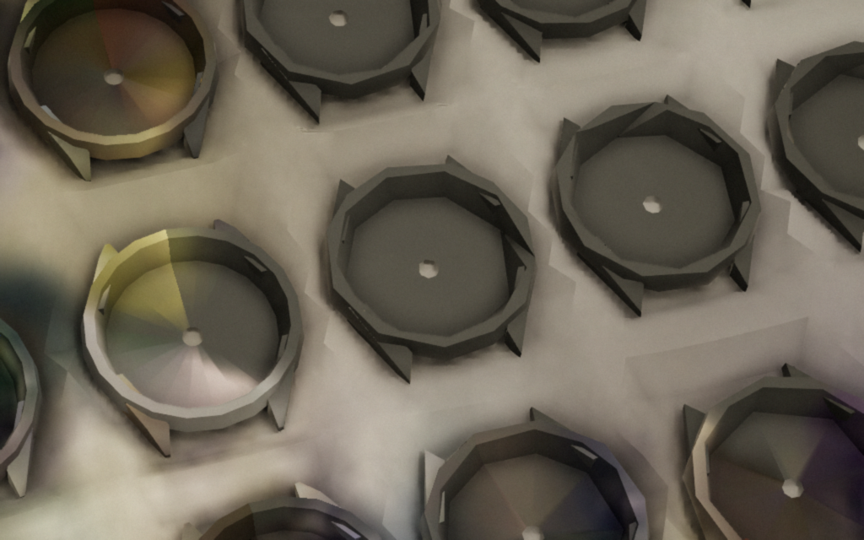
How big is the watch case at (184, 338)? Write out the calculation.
Physical span ≈ 4.6 cm
Edges: (86, 362), (301, 311)
Span in the image = √((301 - 86)² + (362 - 311)²) = 221 px
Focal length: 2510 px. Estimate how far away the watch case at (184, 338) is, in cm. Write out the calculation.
Distance = focal length × physical span / span in the image = 2510 × 4.6 / 221 = 52.2 cm
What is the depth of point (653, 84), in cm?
56.6
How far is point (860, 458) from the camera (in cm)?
52.5
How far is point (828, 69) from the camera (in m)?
0.570
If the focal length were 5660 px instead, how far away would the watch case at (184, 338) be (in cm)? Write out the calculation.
Distance = focal length × physical span / span in the image = 5660 × 4.6 / 221 = 117.8 cm
